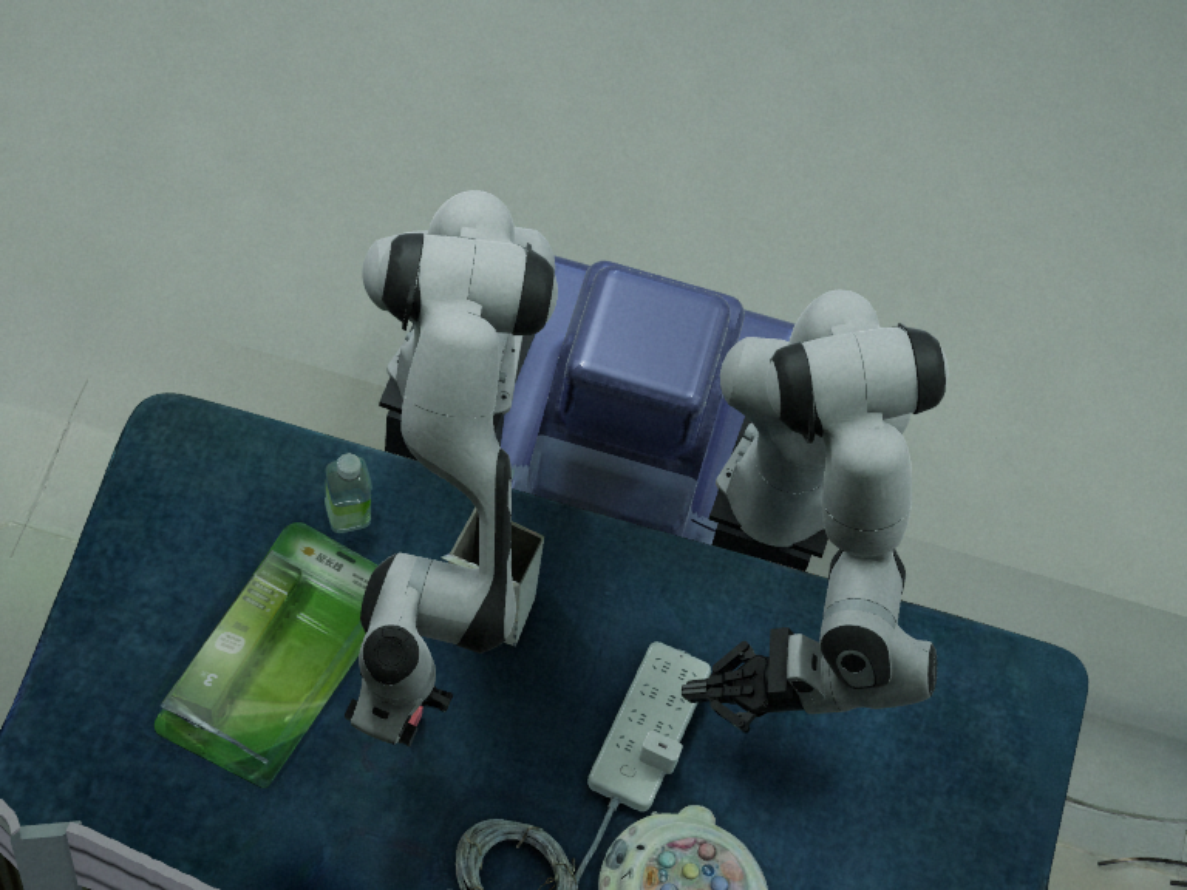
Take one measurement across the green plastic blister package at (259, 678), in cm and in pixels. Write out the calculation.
True size ≈ 36.2 cm
Opposite edges: (205, 758), (349, 549)
Size in the image = √((349 - 205)² + (758 - 549)²) = 254 px
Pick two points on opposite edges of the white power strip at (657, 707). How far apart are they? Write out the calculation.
True size ≈ 24.6 cm
Opposite edges: (612, 808), (683, 650)
Size in the image = √((683 - 612)² + (808 - 650)²) = 173 px
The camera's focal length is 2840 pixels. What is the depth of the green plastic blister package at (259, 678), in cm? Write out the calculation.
Distance = focal length · true size / size in the image = 2840 · 36.2 / 254 = 404.8 cm
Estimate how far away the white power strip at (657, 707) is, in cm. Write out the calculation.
Distance = focal length · true size / size in the image = 2840 · 24.6 / 173 = 403.8 cm
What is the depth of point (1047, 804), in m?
3.90
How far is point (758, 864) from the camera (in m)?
3.80
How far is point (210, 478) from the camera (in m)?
4.01
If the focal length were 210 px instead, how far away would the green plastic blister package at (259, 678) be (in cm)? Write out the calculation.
Distance = focal length · true size / size in the image = 210 · 36.2 / 254 = 29.9 cm
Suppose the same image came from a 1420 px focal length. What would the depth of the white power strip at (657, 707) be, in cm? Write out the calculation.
Distance = focal length · true size / size in the image = 1420 · 24.6 / 173 = 201.9 cm
